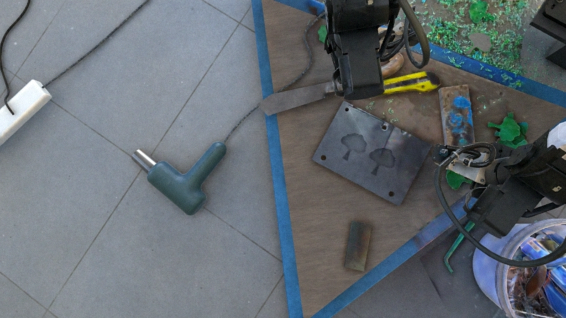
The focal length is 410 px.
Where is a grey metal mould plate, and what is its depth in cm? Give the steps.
Pixel: (399, 158)
Edge pixels: (327, 129), (415, 176)
Size in the image = sqrt((415 - 327)^2 + (176 - 129)^2) = 100 px
Actual size: about 20.0 cm
Depth = focal length * actual size / size in the image = 410 * 20.0 / 100 = 82.0 cm
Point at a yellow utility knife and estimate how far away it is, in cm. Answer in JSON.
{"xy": [426, 80], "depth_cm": 85.0}
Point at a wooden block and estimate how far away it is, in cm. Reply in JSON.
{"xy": [460, 127], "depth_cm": 82.7}
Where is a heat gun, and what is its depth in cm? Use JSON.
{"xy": [161, 173], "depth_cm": 89.4}
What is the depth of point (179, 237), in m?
0.937
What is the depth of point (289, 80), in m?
0.893
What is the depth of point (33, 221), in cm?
97.7
